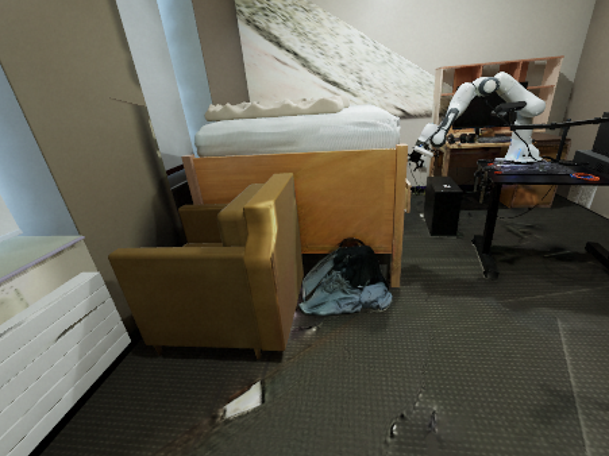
### Say which is nearer to the lens: the blanket at pixel 224,114 or the black box at pixel 438,220.
The blanket.

### How far away from the viewer does the black backpack at pixel 359,262 sit in m?
1.93 m.

### Range to the armchair at pixel 249,259 in m?
1.27 m.

### The spot at 554,234 vs the grey blue clothes at pixel 322,288, which is nearer the lens?
The grey blue clothes at pixel 322,288.

### What's the z-distance of the mattress at pixel 305,135 from the camera in m?
1.80 m.

### Does the spot at 269,221 lie farther from the camera than the spot at 562,321? Reply YES or NO.
NO.

